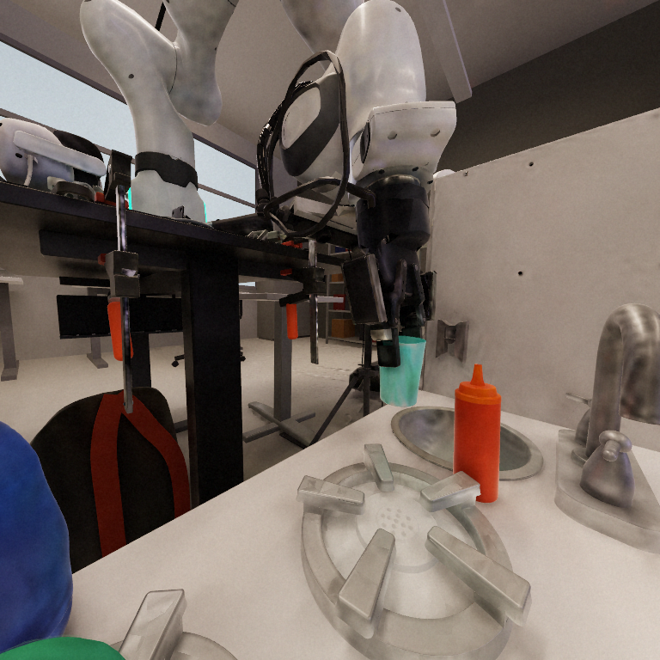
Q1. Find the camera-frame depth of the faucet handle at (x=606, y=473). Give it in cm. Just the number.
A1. 18.8

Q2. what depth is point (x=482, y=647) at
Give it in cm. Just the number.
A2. 10.9

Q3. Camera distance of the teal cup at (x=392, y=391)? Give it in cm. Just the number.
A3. 25.2

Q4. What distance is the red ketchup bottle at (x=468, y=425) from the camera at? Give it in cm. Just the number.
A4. 20.5

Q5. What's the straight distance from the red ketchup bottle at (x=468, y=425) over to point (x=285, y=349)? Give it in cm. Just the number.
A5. 100.0

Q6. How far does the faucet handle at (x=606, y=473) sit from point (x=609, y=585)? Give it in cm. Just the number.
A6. 7.5

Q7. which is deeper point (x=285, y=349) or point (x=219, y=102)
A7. point (x=285, y=349)

